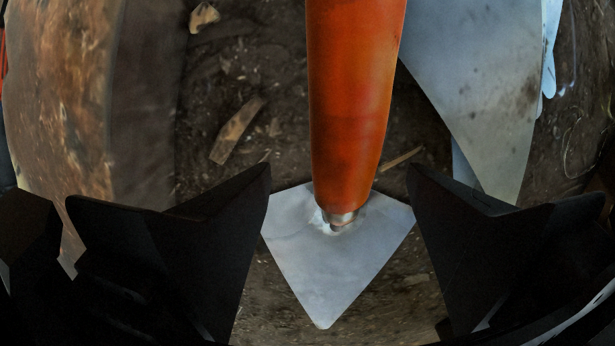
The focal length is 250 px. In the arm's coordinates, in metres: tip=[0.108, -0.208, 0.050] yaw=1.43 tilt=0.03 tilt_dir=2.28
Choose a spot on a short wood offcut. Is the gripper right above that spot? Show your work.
Short wood offcut: pixel (233, 134)
Going straight down, the gripper lands at: (338, 164)
Gap right in the image ≈ -0.061 m
Gap up in the image ≈ 0.002 m
Image right, in the arm's axes = (cos(yaw), sin(yaw)) = (cos(1.43), sin(1.43)) = (0.140, 0.990)
Image up, in the arm's axes = (-sin(yaw), cos(yaw)) = (-0.990, 0.140)
Move = gap right × image right + gap up × image up = -0.061 × (0.140, 0.990) + 0.002 × (-0.990, 0.140) = (-0.011, -0.060) m
Target = tip + move = (0.108, -0.208) + (-0.011, -0.060) = (0.097, -0.268) m
Length of the move = √((-0.011)² + (-0.060)²) = 0.061 m
Lined up (within 0.02 m)? 0.061 ≥ 0.02, so no
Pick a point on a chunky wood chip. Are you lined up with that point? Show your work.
Chunky wood chip: pixel (204, 18)
Going straight down, the gripper lands at: (338, 164)
Gap right in the image ≈ -0.077 m
Gap up in the image ≈ 0.075 m
Image right, in the arm's axes = (cos(yaw), sin(yaw)) = (cos(1.43), sin(1.43)) = (0.140, 0.990)
Image up, in the arm's axes = (-sin(yaw), cos(yaw)) = (-0.990, 0.140)
Move = gap right × image right + gap up × image up = -0.077 × (0.140, 0.990) + 0.075 × (-0.990, 0.140) = (-0.085, -0.066) m
Target = tip + move = (0.108, -0.208) + (-0.085, -0.066) = (0.023, -0.274) m
Length of the move = √((-0.085)² + (-0.066)²) = 0.108 m
Lined up (within 0.02 m)? 0.108 ≥ 0.02, so no
